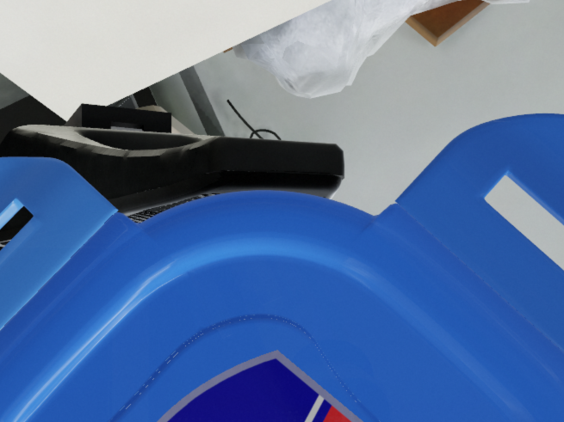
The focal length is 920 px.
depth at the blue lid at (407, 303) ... 0.115 m
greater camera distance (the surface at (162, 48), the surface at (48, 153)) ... The surface at (162, 48)
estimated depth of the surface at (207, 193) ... 0.128 m
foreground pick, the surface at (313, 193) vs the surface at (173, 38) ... The surface at (313, 193)
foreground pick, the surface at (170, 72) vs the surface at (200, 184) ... The surface at (200, 184)
